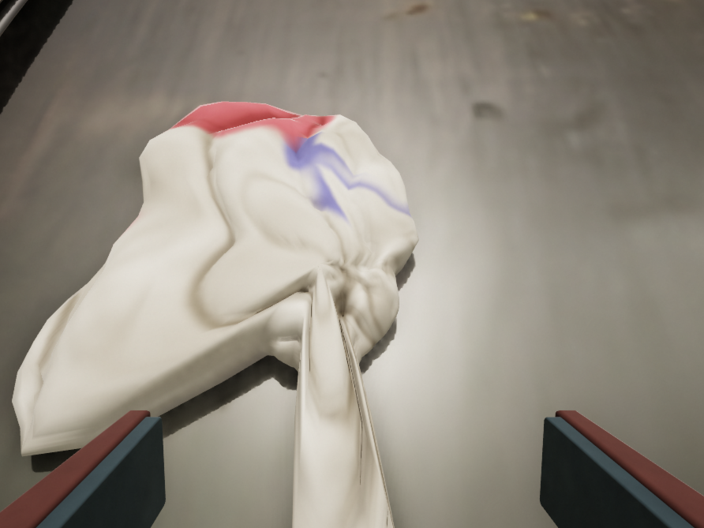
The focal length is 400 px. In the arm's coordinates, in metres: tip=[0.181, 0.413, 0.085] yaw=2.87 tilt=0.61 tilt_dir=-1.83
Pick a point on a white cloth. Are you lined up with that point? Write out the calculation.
White cloth: pixel (305, 250)
Going straight down, the gripper lands at: (348, 436)
Offset right in the image ≈ -0.014 m
Offset up in the image ≈ 0.056 m
Image right, in the arm's axes = (cos(yaw), sin(yaw)) = (cos(2.87), sin(2.87)) = (-0.963, 0.268)
Image up, in the arm's axes = (-sin(yaw), cos(yaw)) = (-0.268, -0.963)
Move = offset right × image right + offset up × image up = -0.014 × (-0.963, 0.268) + 0.056 × (-0.268, -0.963) = (-0.002, -0.058) m
Goal = tip + move = (0.181, 0.413) + (-0.002, -0.058) = (0.179, 0.355) m
Distance to move = √((-0.002)² + (-0.058)²) = 0.058 m
Lined up (within 0.02 m)? 0.058 ≥ 0.02, so no
